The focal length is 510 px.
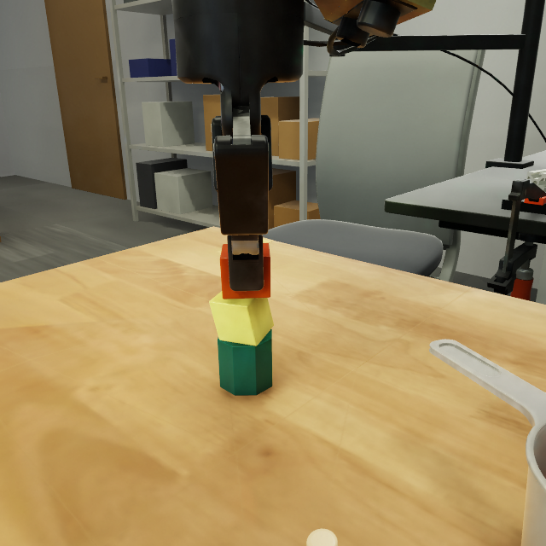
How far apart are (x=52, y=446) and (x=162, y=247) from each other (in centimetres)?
40.9

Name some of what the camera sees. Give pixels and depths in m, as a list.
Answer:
- yellow block (230, 328): 0.341 m
- green block (246, 379): 0.348 m

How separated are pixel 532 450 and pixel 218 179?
18.8cm

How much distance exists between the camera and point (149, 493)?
0.883ft

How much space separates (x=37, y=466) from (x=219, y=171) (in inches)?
7.68

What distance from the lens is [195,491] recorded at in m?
0.270

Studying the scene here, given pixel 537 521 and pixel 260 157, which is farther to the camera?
pixel 260 157

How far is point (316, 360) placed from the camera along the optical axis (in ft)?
1.307

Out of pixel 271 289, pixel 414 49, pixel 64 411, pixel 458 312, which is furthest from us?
pixel 414 49

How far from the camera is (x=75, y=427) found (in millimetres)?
323

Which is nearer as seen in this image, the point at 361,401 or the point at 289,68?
the point at 289,68

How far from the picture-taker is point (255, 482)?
0.276 meters

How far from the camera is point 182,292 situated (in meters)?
0.537

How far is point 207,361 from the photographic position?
40.0 cm

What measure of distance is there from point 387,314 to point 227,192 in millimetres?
257

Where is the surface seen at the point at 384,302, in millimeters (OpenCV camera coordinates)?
(109, 29, 504)

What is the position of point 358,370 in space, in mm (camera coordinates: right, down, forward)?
(64, 73, 383)

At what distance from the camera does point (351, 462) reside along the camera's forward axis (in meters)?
0.289
